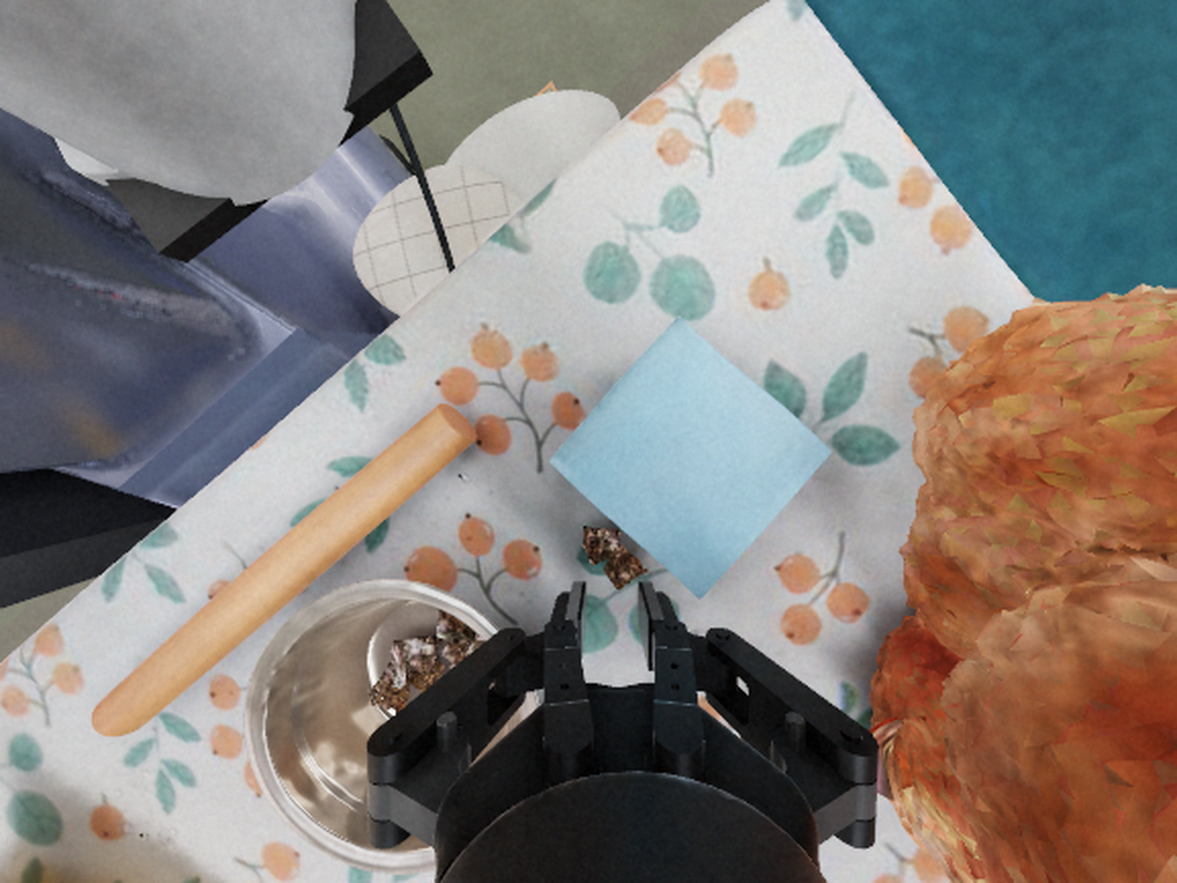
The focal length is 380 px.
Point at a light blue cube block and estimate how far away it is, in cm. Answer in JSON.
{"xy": [717, 451], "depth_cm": 13.7}
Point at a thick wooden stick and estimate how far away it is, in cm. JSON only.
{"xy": [139, 688], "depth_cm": 19.3}
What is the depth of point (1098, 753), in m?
0.064
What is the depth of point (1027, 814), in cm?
7.6
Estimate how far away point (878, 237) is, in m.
0.199
